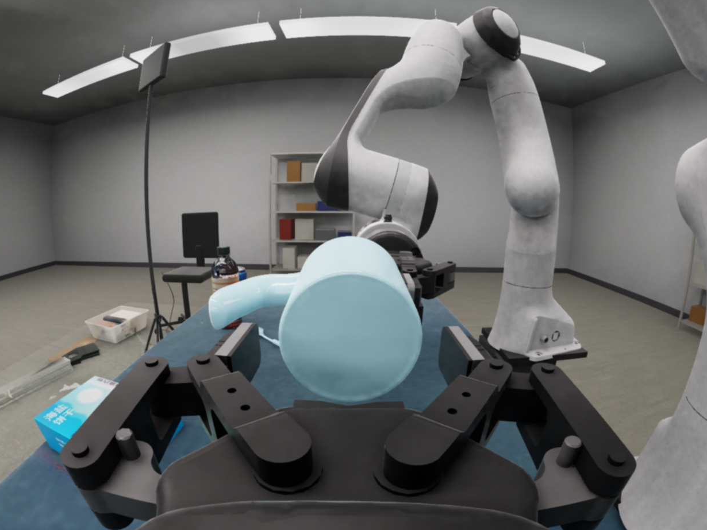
(1) Which is at a greater distance from the camera, the spot at pixel (x=376, y=331) or the spot at pixel (x=54, y=459)?
Solution: spot at pixel (x=54, y=459)
(2) Between the spot at pixel (x=362, y=402) and the light blue cup @ (x=367, y=318), how far is it, in cm? Just the number.
Solution: 36.3
(3) Of the spot at pixel (x=362, y=402) and the light blue cup @ (x=367, y=318), is the latter farther from the camera?
Solution: no
(4) Let me know whether the spot at pixel (x=540, y=221) is farther from the camera than 40 centimeters.
Solution: yes
(5) The spot at pixel (x=231, y=300): less than 9 centimeters from camera?
Solution: no
(6) Give the depth of the spot at pixel (x=233, y=388) relative to the camera. Use cm. Just the number.
Solution: 7.8
(7) Please report the distance between the lens and the spot at pixel (x=525, y=239). Use cm. Just the number.
Solution: 58.1
